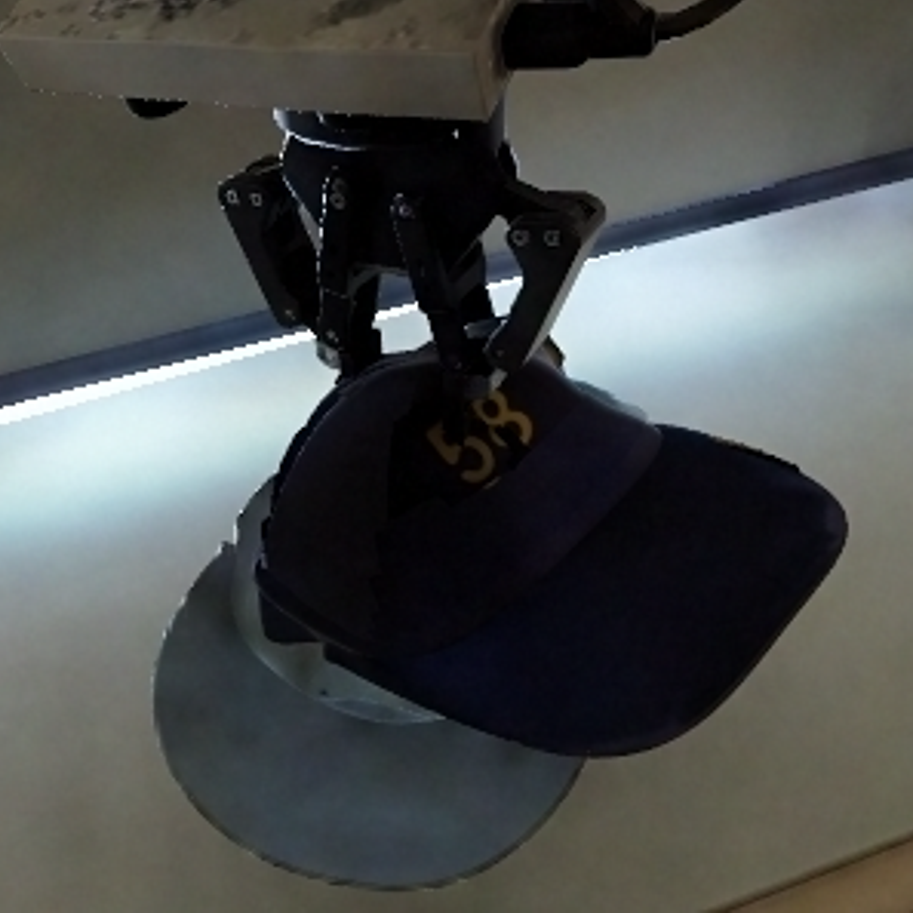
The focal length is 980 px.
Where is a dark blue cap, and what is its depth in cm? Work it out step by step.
Location: (551, 573)
Endpoints: (292, 436), (770, 647)
Apparent size = √((770 − 292)² + (647 − 436)²) = 522 px
Physical size ≈ 17.6 cm
Depth = focal length × physical size ÷ apparent size = 980 × 17.6 ÷ 522 = 33.0 cm
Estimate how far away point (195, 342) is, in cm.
59.4
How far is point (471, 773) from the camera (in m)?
0.347
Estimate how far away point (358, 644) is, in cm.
35.7
